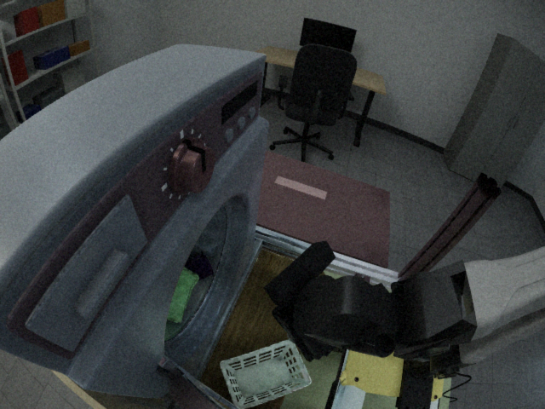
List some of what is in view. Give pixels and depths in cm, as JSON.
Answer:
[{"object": "laundry machine dial", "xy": [196, 158], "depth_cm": 18.3}, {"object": "laundry machine soap drawer", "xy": [77, 290], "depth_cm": 10.9}, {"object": "purple towel", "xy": [203, 264], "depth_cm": 43.4}, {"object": "white basket", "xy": [269, 375], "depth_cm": 44.2}]

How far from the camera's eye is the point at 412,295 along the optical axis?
201mm

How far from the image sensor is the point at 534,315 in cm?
17.1

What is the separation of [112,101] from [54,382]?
1682mm

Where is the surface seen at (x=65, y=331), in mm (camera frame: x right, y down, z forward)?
(-120, 74, 101)

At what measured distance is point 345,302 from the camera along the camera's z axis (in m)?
0.185

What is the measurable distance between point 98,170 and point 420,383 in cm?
55.4

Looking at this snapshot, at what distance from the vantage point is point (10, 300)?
2.70 inches

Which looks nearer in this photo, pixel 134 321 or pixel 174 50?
pixel 134 321

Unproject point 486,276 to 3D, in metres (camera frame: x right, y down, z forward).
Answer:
(0.185, 0.062, 0.161)

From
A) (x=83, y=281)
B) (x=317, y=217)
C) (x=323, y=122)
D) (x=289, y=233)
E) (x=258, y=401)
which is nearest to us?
(x=83, y=281)

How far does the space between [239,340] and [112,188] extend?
0.467m

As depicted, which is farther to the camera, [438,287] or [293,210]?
[293,210]

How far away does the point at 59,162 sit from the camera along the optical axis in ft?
0.368

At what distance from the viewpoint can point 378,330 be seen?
0.188 meters

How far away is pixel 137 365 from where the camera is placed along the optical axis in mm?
177

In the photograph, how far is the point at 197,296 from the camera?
0.446 meters

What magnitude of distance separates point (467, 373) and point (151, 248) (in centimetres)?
203.0
